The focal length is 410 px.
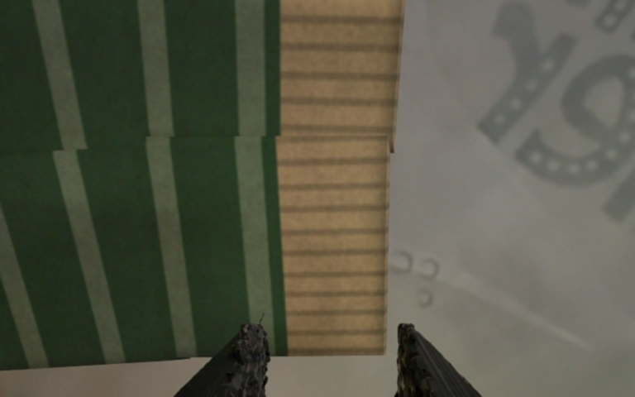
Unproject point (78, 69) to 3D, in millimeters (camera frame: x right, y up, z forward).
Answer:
(-65, 35, 112)

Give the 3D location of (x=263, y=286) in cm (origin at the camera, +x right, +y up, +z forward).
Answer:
(-1.7, -2.8, 13.0)

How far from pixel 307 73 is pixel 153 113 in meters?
0.04

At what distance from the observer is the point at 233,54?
11.0cm

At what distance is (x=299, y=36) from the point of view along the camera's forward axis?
0.11 meters

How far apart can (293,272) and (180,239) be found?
3.6 cm

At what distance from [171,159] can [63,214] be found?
0.04 metres

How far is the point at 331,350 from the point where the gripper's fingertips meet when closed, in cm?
4.0

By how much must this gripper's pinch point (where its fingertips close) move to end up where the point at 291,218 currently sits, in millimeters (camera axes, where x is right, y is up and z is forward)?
(-11, 29, 25)

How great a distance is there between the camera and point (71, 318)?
0.13 meters

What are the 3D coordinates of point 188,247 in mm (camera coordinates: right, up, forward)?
(-39, -15, 126)

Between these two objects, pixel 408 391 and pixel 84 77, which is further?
pixel 84 77

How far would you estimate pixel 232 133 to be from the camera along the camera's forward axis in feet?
0.38

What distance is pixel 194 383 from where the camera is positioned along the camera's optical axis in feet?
0.23

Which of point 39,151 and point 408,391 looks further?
point 39,151

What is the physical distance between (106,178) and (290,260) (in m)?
0.06

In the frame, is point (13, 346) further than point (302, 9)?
Yes

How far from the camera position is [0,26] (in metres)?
0.11

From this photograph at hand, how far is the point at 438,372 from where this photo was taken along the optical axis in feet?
0.24

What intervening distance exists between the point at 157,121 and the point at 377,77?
62 millimetres

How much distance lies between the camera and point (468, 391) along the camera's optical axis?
0.07m

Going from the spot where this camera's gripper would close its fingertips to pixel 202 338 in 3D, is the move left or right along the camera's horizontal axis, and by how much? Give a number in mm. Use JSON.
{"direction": "left", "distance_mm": 41}

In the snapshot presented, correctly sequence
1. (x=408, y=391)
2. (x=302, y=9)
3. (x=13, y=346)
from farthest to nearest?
1. (x=13, y=346)
2. (x=302, y=9)
3. (x=408, y=391)

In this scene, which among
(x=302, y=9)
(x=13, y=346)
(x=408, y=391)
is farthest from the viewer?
(x=13, y=346)

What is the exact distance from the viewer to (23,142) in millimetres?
118

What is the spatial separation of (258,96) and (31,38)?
0.202 ft
